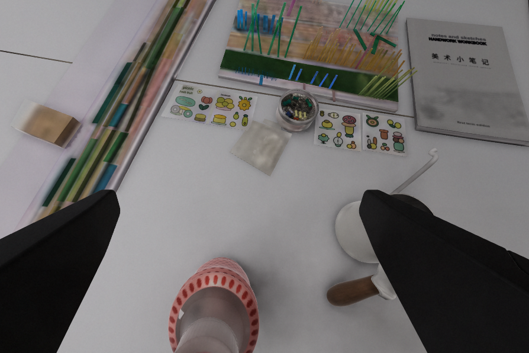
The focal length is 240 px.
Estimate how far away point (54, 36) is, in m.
0.45
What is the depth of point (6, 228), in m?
0.33
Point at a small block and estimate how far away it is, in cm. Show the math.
Pixel: (51, 127)
Edge pixels: (17, 112), (73, 134)
Apparent span = √((73 − 17)² + (134 − 112)²) = 60 px
Real span ≈ 8.8 cm
Depth = focal length × real span ÷ apparent span = 240 × 8.8 ÷ 60 = 35.2 cm
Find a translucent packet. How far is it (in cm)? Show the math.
Pixel: (261, 146)
Edge pixels: (244, 132), (281, 154)
Apparent span = √((281 − 244)² + (154 − 132)²) = 43 px
Real span ≈ 6.9 cm
Depth = focal length × real span ÷ apparent span = 240 × 6.9 ÷ 43 = 38.5 cm
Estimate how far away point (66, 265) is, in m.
0.06
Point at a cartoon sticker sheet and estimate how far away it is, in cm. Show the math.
Pixel: (329, 128)
Edge pixels: (314, 126), (360, 132)
Apparent span = √((360 − 314)² + (132 − 126)²) = 46 px
Real span ≈ 7.3 cm
Depth = focal length × real span ÷ apparent span = 240 × 7.3 ÷ 46 = 38.1 cm
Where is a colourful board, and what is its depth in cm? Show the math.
Pixel: (326, 31)
Edge pixels: (234, 20), (402, 53)
Apparent span = √((402 − 234)² + (53 − 20)²) = 171 px
Real span ≈ 30.8 cm
Depth = focal length × real span ÷ apparent span = 240 × 30.8 ÷ 171 = 43.2 cm
